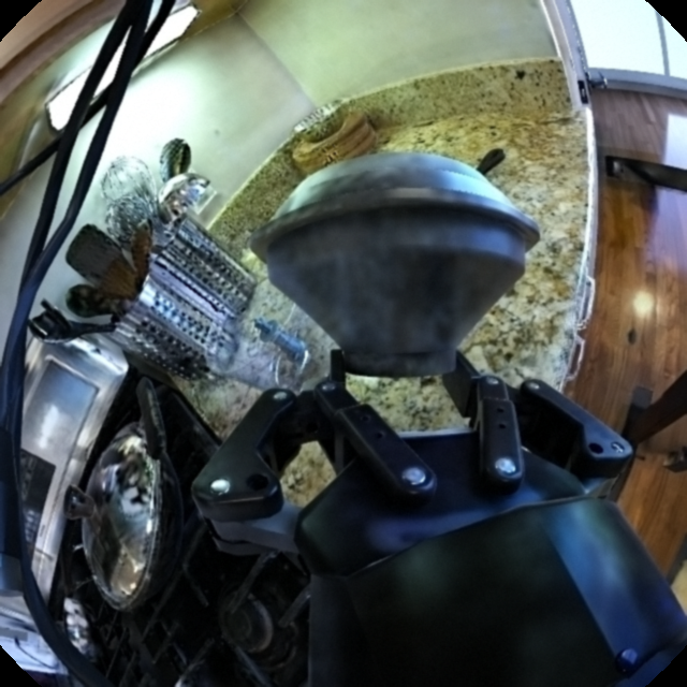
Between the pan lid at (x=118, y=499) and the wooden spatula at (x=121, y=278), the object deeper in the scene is the wooden spatula.
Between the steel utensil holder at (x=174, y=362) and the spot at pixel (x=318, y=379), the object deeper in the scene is the steel utensil holder at (x=174, y=362).
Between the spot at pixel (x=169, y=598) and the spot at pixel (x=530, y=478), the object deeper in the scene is the spot at pixel (x=169, y=598).
